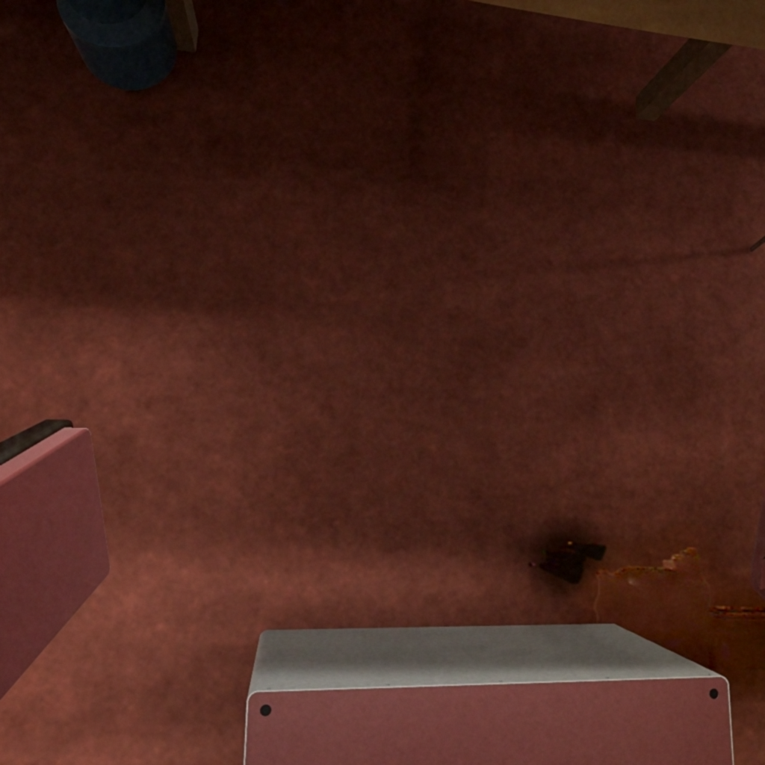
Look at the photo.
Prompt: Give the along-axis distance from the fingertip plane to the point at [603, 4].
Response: 24.9 cm

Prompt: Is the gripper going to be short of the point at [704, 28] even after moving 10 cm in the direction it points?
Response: yes

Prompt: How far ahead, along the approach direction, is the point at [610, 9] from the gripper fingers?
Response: 25.1 cm

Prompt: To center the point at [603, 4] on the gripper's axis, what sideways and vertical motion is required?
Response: 8.6 cm right, 13.3 cm up

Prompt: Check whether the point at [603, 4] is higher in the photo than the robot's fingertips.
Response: yes

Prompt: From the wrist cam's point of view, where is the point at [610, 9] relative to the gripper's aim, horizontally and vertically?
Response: 9.0 cm right, 13.1 cm up

